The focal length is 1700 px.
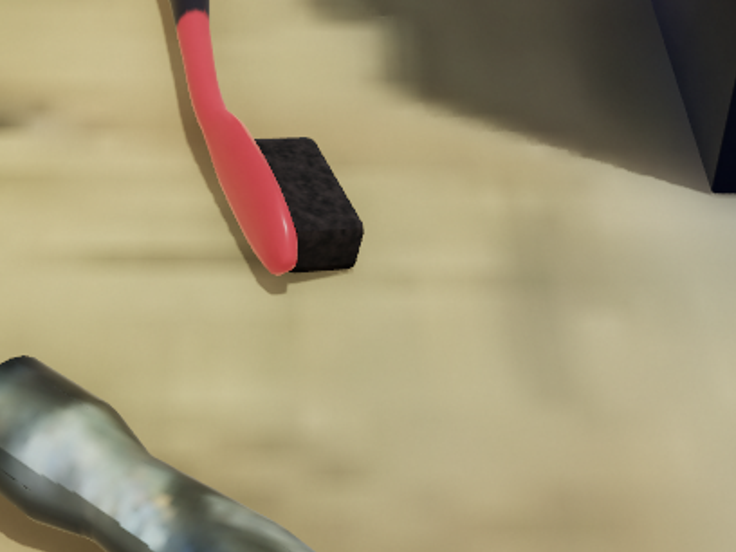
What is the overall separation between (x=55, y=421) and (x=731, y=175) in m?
0.12

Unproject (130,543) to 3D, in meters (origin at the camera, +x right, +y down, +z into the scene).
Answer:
(-0.029, 0.033, 0.209)

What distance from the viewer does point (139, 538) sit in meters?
0.21

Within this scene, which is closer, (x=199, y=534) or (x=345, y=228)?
(x=199, y=534)

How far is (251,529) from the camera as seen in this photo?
0.21 meters

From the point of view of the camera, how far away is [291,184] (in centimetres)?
26.4

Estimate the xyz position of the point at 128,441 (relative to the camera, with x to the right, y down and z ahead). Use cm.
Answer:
(-3.0, 2.1, 21.7)

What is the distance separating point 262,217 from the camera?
25.9 centimetres

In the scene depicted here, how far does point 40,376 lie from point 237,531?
3.6cm

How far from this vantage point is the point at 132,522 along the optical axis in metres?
0.21

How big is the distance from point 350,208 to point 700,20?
0.240 feet

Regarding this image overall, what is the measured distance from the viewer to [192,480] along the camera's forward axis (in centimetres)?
21.3

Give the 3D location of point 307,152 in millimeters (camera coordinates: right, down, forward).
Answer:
(-10, -20, 272)

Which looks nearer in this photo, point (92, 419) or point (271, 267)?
point (92, 419)

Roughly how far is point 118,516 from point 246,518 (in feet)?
0.05

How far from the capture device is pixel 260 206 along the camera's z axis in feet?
0.85

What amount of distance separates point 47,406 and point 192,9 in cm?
10.7

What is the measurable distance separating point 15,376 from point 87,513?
2.1 cm

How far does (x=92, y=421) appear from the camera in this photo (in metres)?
0.22

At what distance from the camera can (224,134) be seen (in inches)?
10.71

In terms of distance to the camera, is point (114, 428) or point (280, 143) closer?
point (114, 428)
